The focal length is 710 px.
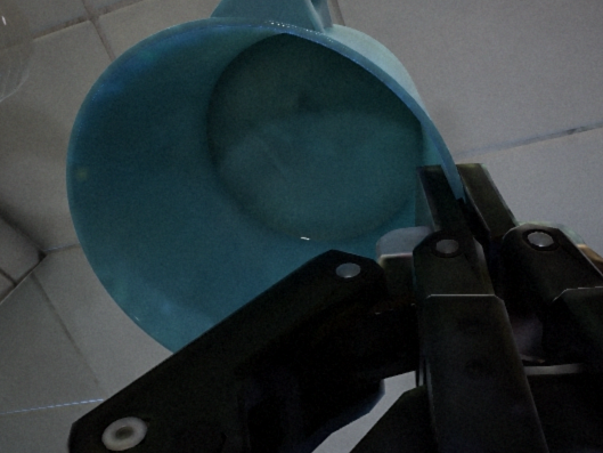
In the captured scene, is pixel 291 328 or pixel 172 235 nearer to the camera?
pixel 291 328

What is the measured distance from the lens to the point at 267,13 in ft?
0.458

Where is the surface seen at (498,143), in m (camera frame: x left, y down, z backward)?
(-0.091, -0.038, -0.327)

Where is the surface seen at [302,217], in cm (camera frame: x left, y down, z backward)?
(0.0, -0.3, -22.3)

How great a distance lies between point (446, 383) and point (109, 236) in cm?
12.2

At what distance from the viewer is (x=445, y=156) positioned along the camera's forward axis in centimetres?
14.4

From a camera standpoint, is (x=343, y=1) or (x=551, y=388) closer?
(x=551, y=388)

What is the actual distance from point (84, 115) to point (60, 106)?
0.718ft

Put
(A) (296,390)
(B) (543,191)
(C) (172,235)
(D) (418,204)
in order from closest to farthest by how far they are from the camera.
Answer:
(A) (296,390) → (D) (418,204) → (C) (172,235) → (B) (543,191)

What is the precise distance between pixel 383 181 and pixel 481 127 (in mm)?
132

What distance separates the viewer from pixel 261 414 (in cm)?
11.1

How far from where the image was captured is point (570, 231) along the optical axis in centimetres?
13.7

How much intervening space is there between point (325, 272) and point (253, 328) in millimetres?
19

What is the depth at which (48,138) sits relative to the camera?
37.6 centimetres

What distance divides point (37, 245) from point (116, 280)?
0.809 feet

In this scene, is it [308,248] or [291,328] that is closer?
[291,328]

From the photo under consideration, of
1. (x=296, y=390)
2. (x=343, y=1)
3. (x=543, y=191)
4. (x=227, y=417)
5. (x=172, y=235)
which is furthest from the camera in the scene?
(x=543, y=191)

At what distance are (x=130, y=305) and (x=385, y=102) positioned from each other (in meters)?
0.088

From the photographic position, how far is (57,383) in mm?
468

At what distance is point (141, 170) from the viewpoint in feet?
0.635

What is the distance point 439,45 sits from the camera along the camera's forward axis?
31.1 centimetres

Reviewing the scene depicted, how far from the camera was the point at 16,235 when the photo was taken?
40.4 cm

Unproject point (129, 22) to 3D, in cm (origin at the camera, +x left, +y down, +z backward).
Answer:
(8.0, -9.5, -33.5)
